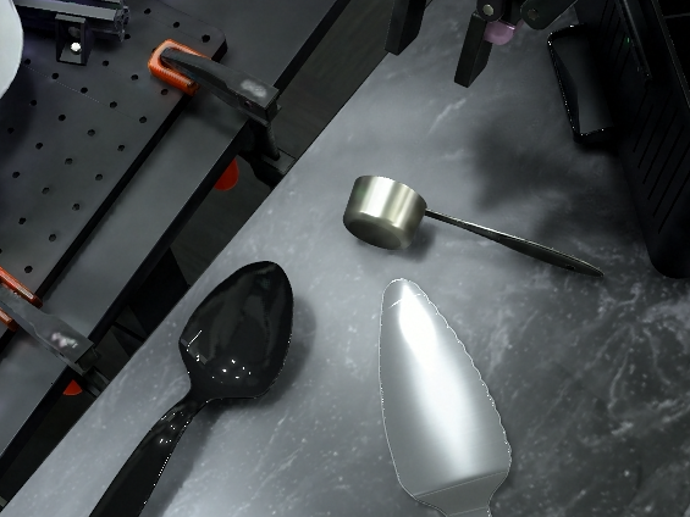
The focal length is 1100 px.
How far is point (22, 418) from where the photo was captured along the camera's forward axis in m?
0.679

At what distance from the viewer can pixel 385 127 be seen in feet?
2.140

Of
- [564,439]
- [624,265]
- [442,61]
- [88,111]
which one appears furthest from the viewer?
[88,111]

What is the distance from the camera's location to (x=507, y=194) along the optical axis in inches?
24.80

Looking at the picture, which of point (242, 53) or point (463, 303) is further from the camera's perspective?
point (242, 53)

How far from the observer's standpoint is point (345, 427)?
57.6 centimetres

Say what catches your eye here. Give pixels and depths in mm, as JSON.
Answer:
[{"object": "black spoon", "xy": [260, 306], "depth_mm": 588}, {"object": "silver scoop", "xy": [388, 221], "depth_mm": 583}, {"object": "cake server", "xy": [451, 449], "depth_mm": 559}]

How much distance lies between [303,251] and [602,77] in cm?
20.1

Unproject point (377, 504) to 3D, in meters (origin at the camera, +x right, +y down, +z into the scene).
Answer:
(0.017, 0.124, 0.558)

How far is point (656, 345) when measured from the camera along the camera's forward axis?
588 mm

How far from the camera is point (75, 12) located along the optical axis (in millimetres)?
758

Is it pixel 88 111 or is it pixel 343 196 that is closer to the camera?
pixel 343 196

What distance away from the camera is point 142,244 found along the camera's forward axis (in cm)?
72.5

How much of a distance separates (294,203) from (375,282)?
0.068 meters

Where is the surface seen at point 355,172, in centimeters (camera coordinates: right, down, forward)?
(0.6, -5.0, 64.0)

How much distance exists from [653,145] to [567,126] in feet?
0.265

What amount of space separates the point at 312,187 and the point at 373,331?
9.6 centimetres

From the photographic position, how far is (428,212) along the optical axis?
0.604 m
